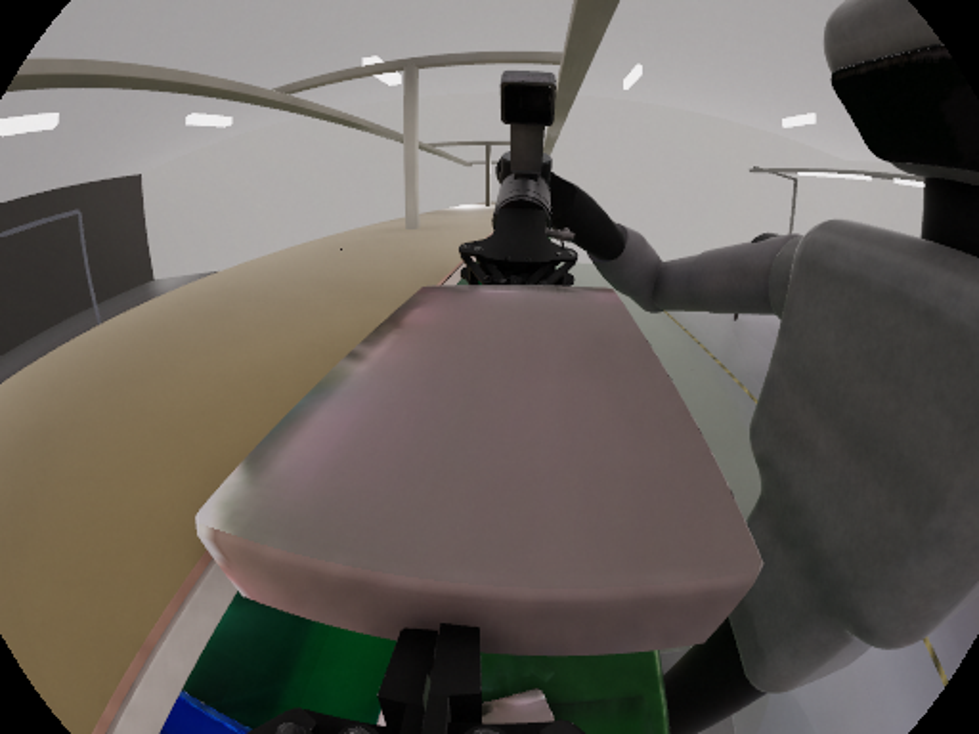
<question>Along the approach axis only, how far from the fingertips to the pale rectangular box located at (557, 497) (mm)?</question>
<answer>Approx. 9 millimetres</answer>
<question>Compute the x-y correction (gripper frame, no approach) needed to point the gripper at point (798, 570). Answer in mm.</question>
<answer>242 millimetres right and 107 millimetres down</answer>
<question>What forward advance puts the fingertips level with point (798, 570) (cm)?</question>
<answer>Approx. 11.9 centimetres</answer>
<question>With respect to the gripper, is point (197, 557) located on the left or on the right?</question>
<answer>Left</answer>
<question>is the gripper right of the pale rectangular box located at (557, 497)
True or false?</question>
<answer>False</answer>
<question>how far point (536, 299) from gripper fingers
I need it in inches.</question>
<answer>Approx. 6.5 inches</answer>
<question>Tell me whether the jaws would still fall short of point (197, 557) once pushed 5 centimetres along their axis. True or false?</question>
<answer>False</answer>
